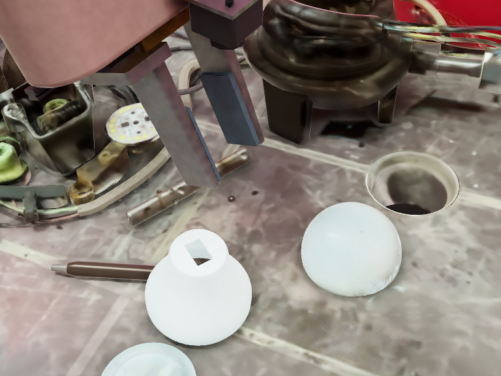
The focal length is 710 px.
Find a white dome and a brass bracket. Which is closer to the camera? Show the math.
White dome: pixel (363, 239), depth ≈ 38.1 cm
Brass bracket: pixel (118, 164), depth ≈ 46.0 cm
Depths: 38.1 < 46.0
Closer to the camera: white dome
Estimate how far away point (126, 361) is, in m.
0.36
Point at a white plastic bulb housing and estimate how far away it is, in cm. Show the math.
Position in the image: (175, 295)
Endpoints: (159, 261), (243, 323)
Apparent span = √((243 - 159)² + (323 - 261)²) = 104 px
Actual span ≈ 5.5 cm
Depth = focal length · actual span / apparent span = 710 · 5.5 / 104 = 37.5 cm
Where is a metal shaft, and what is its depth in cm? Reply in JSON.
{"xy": [167, 195], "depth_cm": 44.1}
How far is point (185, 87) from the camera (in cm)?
51.6
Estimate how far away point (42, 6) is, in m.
0.26
